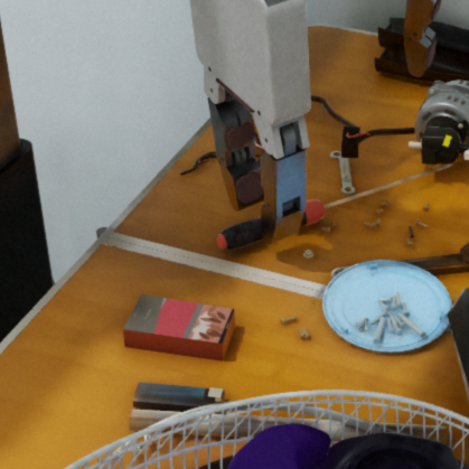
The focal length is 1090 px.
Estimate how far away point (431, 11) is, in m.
1.232
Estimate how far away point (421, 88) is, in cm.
145.5
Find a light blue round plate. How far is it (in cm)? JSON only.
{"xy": [354, 283], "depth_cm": 109.4}
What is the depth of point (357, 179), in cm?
126.8
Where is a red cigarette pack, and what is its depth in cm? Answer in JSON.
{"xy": [166, 326], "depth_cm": 101.1}
